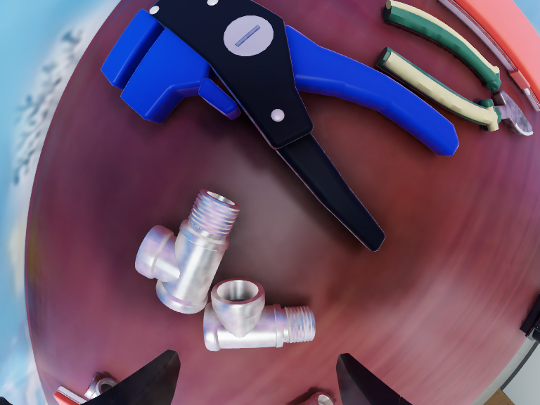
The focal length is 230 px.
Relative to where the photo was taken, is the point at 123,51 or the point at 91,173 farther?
the point at 91,173

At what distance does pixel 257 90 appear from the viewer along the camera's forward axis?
3.20 inches

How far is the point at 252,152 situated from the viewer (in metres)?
0.105

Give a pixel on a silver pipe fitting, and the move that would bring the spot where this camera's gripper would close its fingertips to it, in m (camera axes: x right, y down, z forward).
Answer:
(228,310), offset (-0.012, -0.024, 0.008)

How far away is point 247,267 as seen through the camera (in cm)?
11.4

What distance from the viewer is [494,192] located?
11.2 cm

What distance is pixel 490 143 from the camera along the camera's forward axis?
0.106 m

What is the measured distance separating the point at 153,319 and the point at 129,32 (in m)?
0.159

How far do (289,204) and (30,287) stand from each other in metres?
0.229

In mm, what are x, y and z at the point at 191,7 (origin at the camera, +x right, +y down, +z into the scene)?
(-34, -85, 73)

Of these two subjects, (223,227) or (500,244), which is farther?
(500,244)

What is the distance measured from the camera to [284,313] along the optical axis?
105 mm

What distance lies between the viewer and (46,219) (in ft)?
0.350

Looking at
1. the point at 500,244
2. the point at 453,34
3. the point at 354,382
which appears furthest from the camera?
the point at 500,244

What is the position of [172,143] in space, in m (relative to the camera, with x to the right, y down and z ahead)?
(-0.047, -0.028, 0.103)

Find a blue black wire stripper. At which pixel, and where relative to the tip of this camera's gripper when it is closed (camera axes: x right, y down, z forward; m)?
[147,64], offset (-0.048, -0.129, -0.003)

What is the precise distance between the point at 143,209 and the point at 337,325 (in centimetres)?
12.7

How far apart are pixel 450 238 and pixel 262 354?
139 mm

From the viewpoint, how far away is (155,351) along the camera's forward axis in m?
0.123
